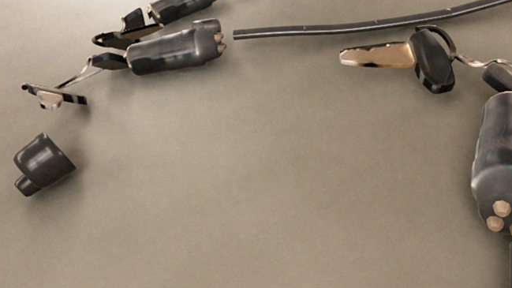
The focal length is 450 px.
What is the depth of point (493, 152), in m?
0.120
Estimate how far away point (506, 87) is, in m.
0.151
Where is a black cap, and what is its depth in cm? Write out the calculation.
Pixel: (39, 174)
Edge pixels: (15, 186), (59, 149)
Apparent size = √((59 - 15)² + (186 - 149)²) = 57 px
True size ≈ 2.1 cm
Depth = focal length · true size / apparent size = 450 · 2.1 / 57 = 16.6 cm
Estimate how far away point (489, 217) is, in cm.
11.4
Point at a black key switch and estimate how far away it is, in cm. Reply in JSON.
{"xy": [190, 5], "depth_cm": 29.3}
